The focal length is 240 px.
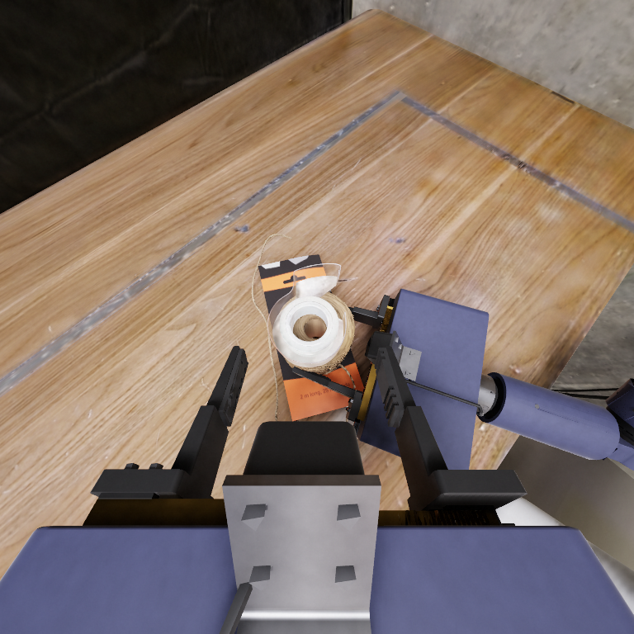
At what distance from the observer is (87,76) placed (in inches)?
13.36

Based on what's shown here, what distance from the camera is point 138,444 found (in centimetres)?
26.5

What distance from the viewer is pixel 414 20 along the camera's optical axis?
544 millimetres

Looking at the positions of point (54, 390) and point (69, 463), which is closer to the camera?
point (69, 463)

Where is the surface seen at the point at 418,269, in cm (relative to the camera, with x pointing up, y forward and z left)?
(6.8, 33.7, -14.6)

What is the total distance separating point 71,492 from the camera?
0.820ft

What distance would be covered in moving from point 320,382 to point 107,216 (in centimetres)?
42.3

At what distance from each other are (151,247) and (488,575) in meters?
0.442

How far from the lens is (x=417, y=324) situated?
22.2 cm

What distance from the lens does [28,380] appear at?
288mm

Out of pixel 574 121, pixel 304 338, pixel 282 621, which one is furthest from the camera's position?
pixel 574 121

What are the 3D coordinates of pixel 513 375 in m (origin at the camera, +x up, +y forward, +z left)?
(-0.071, 0.288, -0.241)

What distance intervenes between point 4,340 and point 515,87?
0.954m

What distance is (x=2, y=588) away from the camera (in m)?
0.053

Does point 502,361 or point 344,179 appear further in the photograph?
point 344,179

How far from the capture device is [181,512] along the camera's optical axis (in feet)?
0.223

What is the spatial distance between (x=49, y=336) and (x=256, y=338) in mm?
269

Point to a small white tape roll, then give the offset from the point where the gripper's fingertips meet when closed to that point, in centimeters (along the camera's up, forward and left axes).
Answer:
[297, 354], offset (-0.7, 5.1, 1.3)
